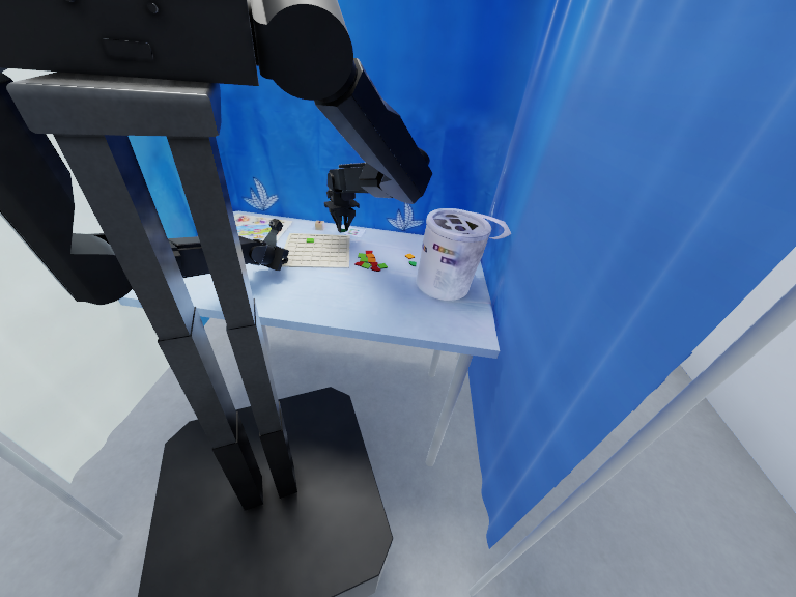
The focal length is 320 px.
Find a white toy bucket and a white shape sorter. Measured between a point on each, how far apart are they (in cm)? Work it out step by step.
White toy bucket: pixel (444, 281), depth ≈ 90.0 cm
White shape sorter: pixel (485, 229), depth ≈ 85.8 cm
Gap in the image plane ≈ 17.4 cm
Depth gap = 90.0 − 85.8 = 4.2 cm
Distance = √(gap in the image plane² + depth gap²) = √(17.4² + 4.2²) = 17.9 cm
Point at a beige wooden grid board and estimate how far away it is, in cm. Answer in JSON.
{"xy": [330, 246], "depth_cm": 111.7}
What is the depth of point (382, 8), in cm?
87.3
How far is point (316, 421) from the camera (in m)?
1.125
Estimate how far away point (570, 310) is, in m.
0.530
